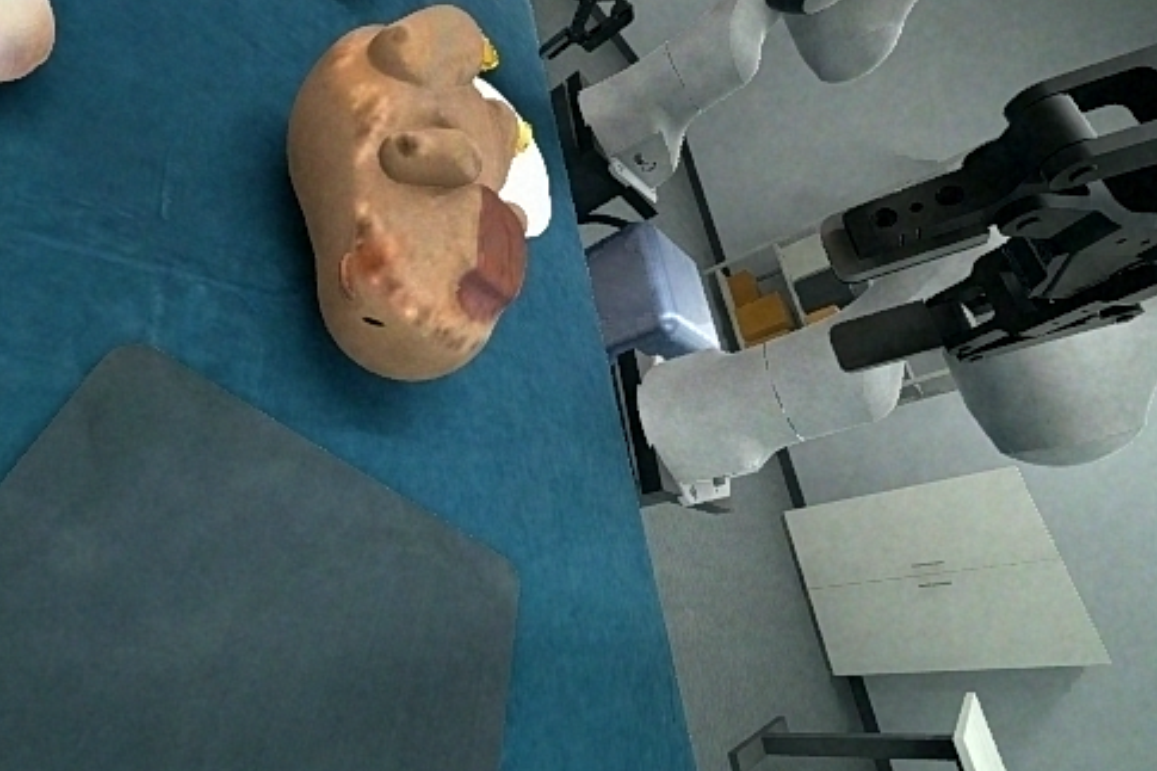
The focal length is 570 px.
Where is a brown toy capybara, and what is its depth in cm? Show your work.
Position in the image: (387, 211)
Edge pixels: (375, 24), (454, 369)
Apparent size = √((454 − 375)² + (369 − 24)²) = 354 px
Physical size ≈ 19.5 cm
Depth = focal length × physical size / apparent size = 570 × 19.5 / 354 = 31.4 cm
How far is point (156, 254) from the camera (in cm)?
29.1
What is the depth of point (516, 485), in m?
0.451
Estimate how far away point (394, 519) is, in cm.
34.5
